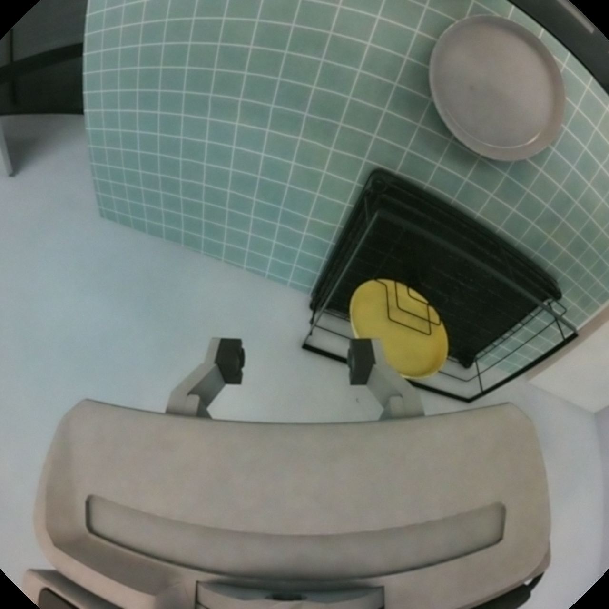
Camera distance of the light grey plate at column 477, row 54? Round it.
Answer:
approximately 18 cm
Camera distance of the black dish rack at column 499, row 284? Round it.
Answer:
approximately 42 cm
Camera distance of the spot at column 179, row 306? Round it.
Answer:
approximately 48 cm
